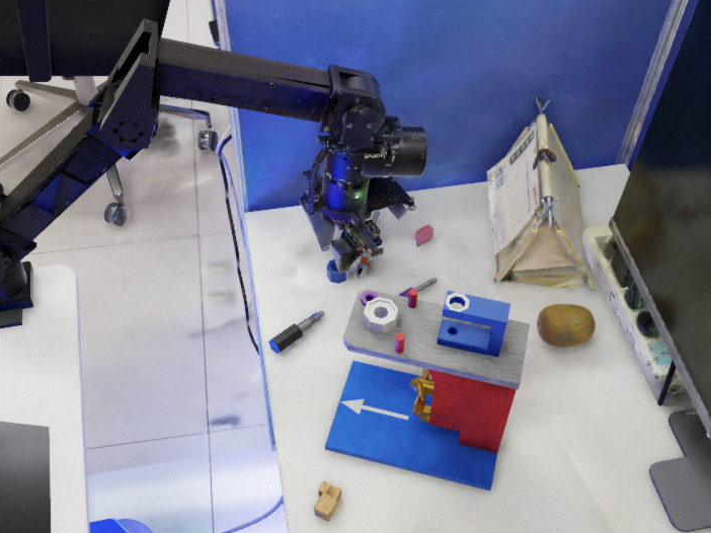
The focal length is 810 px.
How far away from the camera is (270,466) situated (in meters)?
1.744

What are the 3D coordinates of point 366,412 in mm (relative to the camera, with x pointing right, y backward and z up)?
(13, -978, -176)

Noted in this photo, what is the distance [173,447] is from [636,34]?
1246 mm

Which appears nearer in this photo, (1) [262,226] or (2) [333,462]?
(2) [333,462]

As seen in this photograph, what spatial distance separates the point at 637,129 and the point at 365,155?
1.661 ft

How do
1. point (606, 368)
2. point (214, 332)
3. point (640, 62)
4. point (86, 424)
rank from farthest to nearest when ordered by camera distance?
point (214, 332) > point (86, 424) > point (640, 62) > point (606, 368)

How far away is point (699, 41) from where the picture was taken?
0.785 metres

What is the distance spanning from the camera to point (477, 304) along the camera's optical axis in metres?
0.785

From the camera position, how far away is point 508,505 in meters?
0.915

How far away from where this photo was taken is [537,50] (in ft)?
3.563

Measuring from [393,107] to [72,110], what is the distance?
4.748ft

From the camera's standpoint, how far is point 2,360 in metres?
1.024

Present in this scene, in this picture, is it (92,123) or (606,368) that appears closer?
(92,123)

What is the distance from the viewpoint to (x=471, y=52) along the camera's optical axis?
1069 mm

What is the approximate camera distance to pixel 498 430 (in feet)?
2.971

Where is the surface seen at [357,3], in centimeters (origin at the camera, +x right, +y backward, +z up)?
(0.2, -98.3, 31.7)

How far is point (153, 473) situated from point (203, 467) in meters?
0.105
